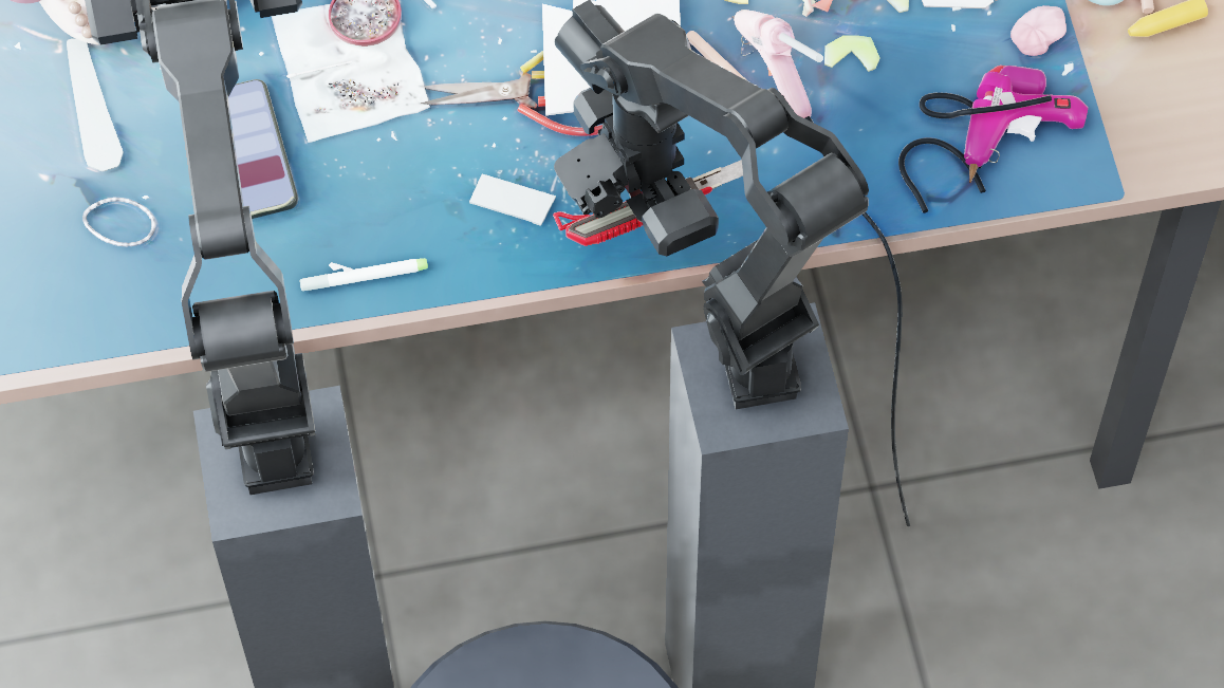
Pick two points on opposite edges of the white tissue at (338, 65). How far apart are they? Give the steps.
Real span: about 12.1 cm
Edge pixels: (289, 79), (405, 48)
Apparent span = sqrt((405 - 289)^2 + (79 - 48)^2) = 120 px
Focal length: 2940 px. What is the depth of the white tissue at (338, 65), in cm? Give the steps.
Distance from the camera = focal length * real span / apparent span = 2940 * 12.1 / 120 = 296.4 cm
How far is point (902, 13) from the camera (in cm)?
296.4
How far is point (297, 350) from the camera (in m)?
2.82
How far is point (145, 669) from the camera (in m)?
3.45
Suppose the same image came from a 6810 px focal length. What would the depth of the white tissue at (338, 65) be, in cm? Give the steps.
Distance from the camera = focal length * real span / apparent span = 6810 * 12.1 / 120 = 686.7 cm
